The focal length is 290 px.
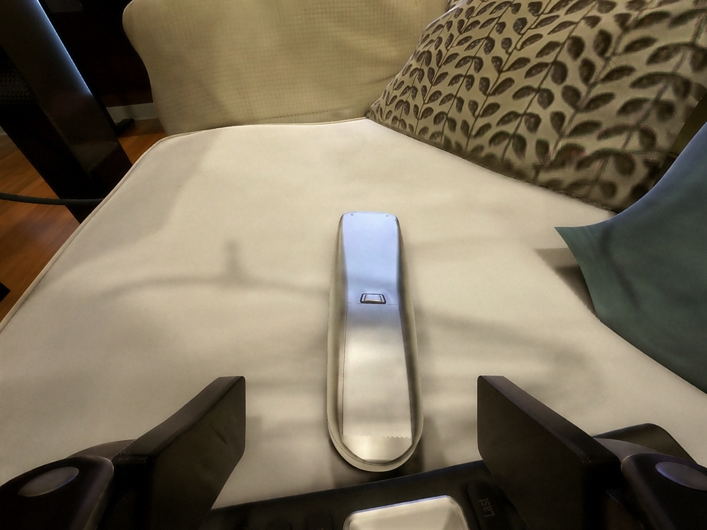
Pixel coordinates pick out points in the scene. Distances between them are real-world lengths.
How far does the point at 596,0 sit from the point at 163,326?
1.369 ft

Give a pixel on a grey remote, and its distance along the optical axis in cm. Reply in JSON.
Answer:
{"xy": [383, 416], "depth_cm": 10.1}

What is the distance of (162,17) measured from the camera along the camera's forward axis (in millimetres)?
440

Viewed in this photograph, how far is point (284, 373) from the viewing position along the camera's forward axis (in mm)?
137

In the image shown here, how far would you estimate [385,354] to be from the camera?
0.386 feet

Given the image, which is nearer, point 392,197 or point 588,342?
point 588,342

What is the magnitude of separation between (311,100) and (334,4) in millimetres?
142

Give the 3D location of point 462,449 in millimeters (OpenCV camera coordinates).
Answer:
(42, 72, 114)

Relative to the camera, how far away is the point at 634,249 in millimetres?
157

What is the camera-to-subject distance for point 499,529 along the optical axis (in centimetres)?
7.5

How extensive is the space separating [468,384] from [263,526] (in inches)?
3.80

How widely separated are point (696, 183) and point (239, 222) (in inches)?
11.17

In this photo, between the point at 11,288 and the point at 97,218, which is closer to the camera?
the point at 97,218

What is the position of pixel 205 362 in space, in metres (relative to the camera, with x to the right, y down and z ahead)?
(-0.072, 0.048, 0.142)

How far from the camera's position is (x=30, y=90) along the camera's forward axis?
0.949 feet

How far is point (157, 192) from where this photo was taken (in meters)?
0.274

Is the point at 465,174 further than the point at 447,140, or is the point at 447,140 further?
the point at 447,140

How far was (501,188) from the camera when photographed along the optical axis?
0.923 feet
